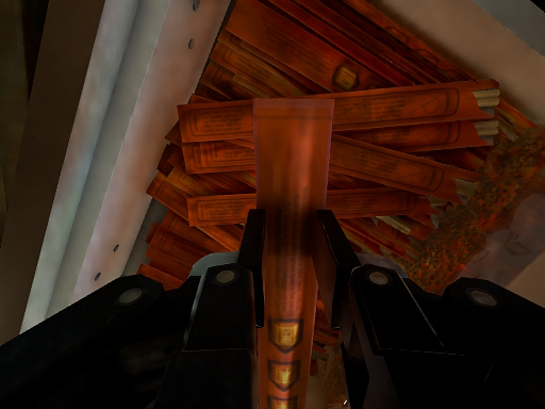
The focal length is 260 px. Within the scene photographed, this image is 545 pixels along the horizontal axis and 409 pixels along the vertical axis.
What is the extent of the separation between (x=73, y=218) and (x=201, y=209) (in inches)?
3.37

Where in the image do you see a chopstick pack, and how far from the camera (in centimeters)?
(225,54), 19.3 centimeters

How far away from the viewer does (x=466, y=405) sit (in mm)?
30

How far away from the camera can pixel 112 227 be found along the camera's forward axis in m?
0.19

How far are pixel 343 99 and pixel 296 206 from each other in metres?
0.12

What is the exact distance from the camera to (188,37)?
162 mm

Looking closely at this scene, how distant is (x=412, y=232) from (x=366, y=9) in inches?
7.42

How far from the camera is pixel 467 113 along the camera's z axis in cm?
18.2

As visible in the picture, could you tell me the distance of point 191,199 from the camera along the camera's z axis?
21.8 centimetres

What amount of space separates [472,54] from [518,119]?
7.1 cm

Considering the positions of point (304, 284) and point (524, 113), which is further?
point (524, 113)

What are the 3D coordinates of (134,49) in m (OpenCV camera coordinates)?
(-0.068, -0.077, 0.129)

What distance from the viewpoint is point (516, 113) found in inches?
7.36

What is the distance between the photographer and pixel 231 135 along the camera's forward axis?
18.8 cm

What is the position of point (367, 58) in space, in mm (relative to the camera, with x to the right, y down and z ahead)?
(68, -105, 187)

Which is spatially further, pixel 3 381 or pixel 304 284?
pixel 304 284

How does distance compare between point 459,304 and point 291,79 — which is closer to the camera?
point 459,304

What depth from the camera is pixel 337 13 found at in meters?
0.18
